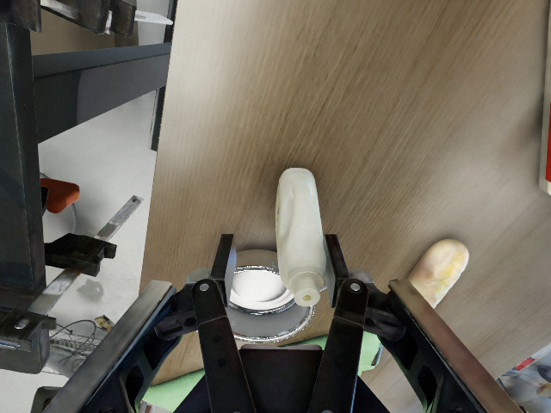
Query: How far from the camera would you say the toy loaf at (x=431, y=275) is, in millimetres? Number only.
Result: 234
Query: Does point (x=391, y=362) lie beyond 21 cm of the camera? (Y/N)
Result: Y
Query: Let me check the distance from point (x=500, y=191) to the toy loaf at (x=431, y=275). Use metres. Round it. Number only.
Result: 0.08
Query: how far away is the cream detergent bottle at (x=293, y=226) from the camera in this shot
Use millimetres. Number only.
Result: 152
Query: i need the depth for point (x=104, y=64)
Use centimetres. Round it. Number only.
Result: 40
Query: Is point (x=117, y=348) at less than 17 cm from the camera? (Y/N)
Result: Y
